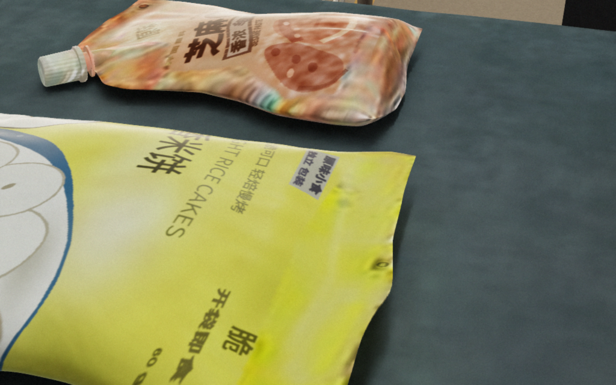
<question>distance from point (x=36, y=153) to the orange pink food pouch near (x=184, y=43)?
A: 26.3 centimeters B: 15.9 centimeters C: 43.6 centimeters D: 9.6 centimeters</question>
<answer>B</answer>
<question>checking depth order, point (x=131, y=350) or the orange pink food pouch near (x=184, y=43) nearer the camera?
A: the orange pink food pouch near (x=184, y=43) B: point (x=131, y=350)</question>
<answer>B</answer>
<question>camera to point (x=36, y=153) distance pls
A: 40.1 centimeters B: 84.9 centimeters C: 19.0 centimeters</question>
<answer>A</answer>
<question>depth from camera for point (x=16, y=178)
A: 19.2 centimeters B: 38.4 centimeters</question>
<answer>B</answer>
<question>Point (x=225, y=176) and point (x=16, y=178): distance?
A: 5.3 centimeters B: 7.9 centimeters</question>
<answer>B</answer>
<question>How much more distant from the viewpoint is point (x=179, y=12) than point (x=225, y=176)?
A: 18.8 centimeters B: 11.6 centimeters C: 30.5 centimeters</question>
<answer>A</answer>
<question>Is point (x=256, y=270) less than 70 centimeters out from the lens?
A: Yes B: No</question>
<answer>A</answer>
